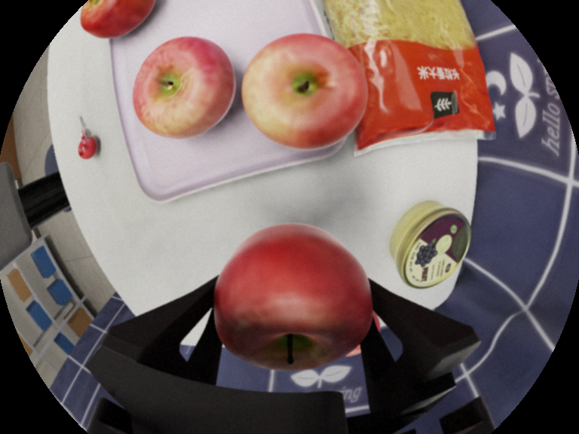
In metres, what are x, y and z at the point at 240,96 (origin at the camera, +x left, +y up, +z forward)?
(0.042, 0.106, 0.153)

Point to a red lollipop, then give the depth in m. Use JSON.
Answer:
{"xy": [87, 151], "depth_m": 0.147}

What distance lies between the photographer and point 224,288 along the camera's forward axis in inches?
3.02

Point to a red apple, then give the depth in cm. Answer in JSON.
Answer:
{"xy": [280, 270], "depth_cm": 6.8}

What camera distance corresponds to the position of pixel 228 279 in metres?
0.08

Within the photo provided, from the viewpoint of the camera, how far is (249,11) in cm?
11.6

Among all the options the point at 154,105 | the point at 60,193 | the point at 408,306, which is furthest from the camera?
the point at 60,193

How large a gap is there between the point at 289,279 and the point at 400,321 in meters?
0.04

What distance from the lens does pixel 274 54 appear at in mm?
87

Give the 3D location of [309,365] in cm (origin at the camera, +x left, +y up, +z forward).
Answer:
(-1.0, -7.2, 8.0)

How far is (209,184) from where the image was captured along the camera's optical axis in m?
0.17

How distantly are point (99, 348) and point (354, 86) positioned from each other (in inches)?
6.07

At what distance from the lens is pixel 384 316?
69 mm

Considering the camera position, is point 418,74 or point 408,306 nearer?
point 408,306

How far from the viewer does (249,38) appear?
130 mm

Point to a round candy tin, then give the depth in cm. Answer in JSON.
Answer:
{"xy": [393, 246], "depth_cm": 20.1}

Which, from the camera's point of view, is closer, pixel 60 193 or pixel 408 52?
pixel 408 52

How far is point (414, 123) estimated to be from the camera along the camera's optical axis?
132mm

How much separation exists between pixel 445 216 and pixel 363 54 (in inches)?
6.26

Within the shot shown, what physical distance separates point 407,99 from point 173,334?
198mm
